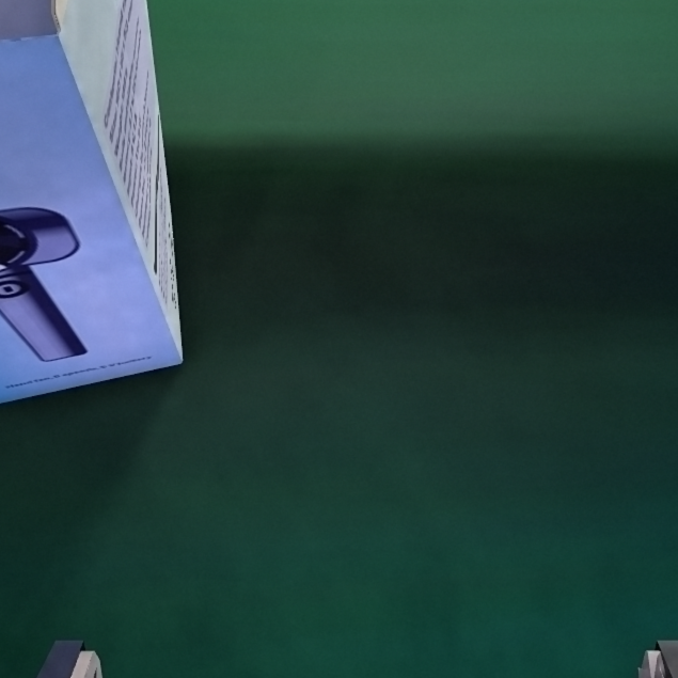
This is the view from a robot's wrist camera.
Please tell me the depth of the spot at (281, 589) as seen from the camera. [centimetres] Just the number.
25.3
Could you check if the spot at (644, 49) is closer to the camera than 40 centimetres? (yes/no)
Yes
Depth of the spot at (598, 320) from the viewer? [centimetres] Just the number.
29.5
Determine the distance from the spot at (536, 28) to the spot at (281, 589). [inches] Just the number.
9.5
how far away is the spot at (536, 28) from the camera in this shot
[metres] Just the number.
0.337
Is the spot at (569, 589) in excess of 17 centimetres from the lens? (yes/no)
Yes
